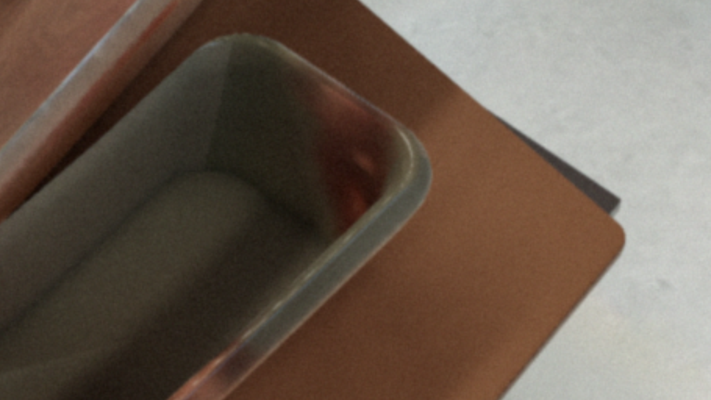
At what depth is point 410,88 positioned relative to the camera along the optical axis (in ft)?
15.448

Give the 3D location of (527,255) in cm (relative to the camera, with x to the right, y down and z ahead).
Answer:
(13.9, 4.5, 464.2)

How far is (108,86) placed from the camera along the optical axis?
4601 millimetres

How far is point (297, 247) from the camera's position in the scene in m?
4.629

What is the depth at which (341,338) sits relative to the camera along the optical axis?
15.091ft

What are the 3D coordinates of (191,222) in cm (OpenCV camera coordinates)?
(-13.3, 1.8, 463.5)

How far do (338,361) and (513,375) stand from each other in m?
0.140

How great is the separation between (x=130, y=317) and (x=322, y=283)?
0.217 metres

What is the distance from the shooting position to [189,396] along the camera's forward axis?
438.8 centimetres

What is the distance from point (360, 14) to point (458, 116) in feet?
0.405

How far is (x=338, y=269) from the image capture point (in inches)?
175.31

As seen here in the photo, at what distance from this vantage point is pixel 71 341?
4.583 m

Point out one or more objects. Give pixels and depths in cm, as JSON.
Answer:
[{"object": "tub", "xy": [192, 253], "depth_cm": 462.3}]

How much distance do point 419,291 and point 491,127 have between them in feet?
0.535

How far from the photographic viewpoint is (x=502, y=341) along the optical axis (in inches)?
181.32
